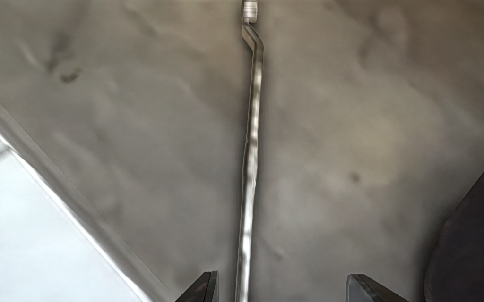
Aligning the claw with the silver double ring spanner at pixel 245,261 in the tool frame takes 6 millimeters to the left and 31 millimeters down.
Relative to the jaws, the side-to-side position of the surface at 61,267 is 59 millimeters to the left.
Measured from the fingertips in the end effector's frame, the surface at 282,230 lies 9 millimeters to the right, 25 millimeters down and 91 millimeters forward.
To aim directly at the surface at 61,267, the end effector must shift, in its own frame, down.
